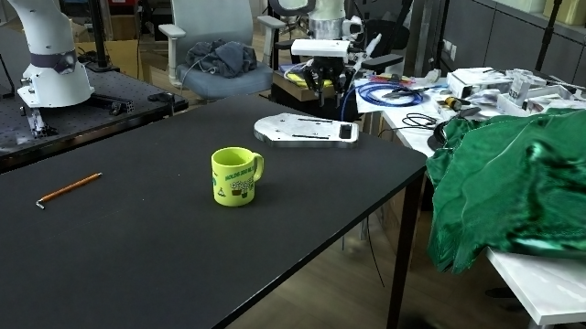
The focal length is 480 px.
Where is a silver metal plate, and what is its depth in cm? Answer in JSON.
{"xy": [306, 133], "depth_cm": 125.9}
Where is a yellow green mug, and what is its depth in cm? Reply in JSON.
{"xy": [236, 186], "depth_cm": 95.9}
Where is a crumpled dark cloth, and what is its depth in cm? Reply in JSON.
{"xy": [231, 61], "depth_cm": 254.2}
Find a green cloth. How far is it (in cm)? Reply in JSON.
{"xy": [482, 197], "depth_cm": 96.1}
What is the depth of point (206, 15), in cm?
277.6
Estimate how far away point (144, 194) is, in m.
1.016
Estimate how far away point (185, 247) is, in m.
0.861
